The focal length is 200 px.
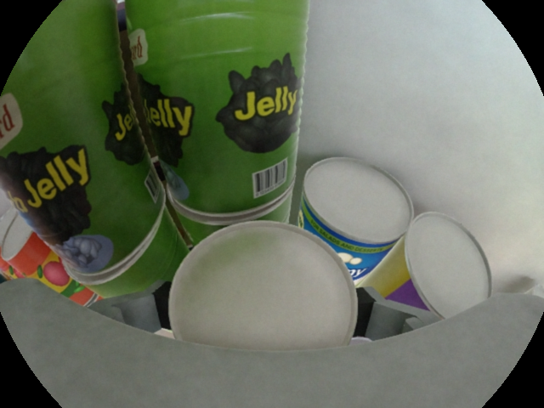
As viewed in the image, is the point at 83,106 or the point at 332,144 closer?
the point at 83,106

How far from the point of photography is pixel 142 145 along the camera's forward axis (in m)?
0.082

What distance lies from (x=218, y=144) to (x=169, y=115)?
0.022 m

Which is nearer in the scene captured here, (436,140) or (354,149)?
(436,140)

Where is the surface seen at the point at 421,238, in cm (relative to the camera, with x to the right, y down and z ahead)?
(8.3, 1.9, 9.0)

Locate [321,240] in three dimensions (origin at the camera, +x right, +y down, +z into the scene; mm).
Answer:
(22, 17, 88)

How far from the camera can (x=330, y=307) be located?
68 mm

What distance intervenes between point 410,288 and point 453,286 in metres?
0.029

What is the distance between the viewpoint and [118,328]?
3.2cm

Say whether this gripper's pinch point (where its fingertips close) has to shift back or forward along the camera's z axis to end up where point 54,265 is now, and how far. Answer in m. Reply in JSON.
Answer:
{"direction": "forward", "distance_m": 0.020}

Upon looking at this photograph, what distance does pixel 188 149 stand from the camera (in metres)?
0.072

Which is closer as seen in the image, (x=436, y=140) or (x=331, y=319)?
(x=331, y=319)

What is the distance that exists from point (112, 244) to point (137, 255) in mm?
15

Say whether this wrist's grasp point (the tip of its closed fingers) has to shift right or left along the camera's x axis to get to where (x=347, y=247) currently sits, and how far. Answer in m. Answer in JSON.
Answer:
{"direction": "right", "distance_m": 0.044}

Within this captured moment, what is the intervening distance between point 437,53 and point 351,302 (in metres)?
0.140

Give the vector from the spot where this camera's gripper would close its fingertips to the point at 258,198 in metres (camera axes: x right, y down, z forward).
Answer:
(-0.003, -0.048, 0.012)

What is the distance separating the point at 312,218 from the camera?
0.108 meters

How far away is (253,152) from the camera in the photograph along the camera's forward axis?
7.9cm

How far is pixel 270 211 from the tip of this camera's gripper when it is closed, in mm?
46

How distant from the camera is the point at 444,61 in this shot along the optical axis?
0.064 metres

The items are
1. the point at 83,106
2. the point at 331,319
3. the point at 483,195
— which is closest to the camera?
the point at 83,106

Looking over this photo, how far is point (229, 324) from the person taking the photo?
0.063 metres

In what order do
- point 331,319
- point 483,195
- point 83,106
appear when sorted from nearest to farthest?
point 83,106 < point 331,319 < point 483,195

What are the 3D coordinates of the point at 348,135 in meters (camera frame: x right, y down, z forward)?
(0.055, -0.049, 0.132)

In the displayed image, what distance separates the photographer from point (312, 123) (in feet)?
0.458

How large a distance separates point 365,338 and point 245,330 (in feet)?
0.352

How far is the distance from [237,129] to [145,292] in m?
0.075
